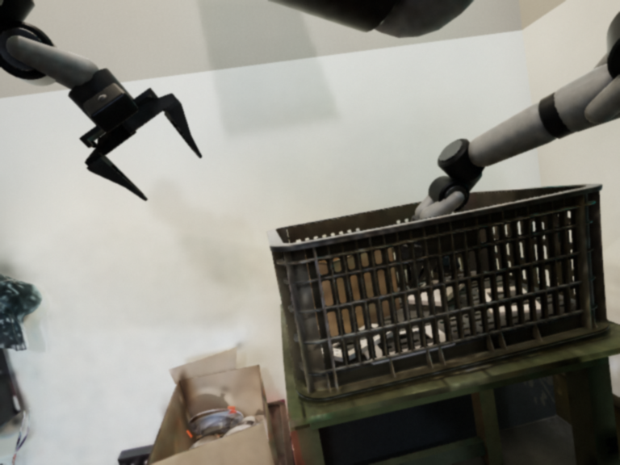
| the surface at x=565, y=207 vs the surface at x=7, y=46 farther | surface at x=565, y=207 |
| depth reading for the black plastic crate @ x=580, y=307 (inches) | 19.9 |
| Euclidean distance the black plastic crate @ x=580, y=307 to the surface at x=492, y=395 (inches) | 21.0 |
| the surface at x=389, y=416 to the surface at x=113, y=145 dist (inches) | 38.3 |
